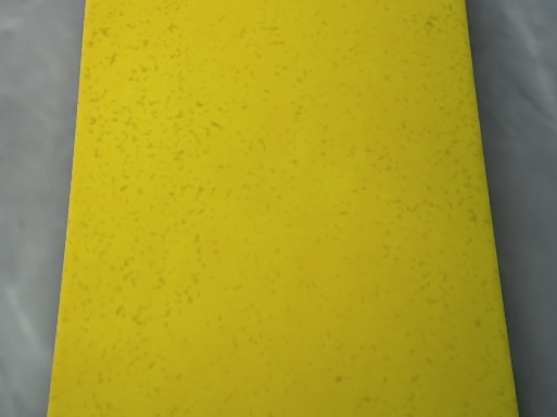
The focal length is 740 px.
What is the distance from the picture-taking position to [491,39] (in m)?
0.147

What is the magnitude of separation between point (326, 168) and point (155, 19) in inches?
1.55

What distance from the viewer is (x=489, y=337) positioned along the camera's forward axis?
0.110 meters

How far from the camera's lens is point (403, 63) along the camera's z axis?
0.402 ft

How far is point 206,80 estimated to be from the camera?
12.0 centimetres

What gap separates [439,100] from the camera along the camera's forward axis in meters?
0.121

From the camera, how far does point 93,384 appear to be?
106 mm

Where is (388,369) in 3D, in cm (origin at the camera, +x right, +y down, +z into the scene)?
(1.5, 2.2, 10.8)

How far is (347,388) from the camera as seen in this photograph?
0.107m

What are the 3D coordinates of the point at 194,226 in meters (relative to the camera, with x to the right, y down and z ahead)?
(-0.013, 0.003, 0.113)

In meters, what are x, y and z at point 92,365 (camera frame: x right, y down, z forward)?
(-0.027, 0.022, 0.107)

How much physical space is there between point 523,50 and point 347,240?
0.062 metres

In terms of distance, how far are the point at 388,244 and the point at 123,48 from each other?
54 millimetres

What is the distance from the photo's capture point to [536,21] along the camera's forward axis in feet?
0.488

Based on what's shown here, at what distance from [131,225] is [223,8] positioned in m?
0.041

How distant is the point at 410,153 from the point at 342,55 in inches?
0.79

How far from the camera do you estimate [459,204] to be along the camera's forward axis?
11.6 centimetres
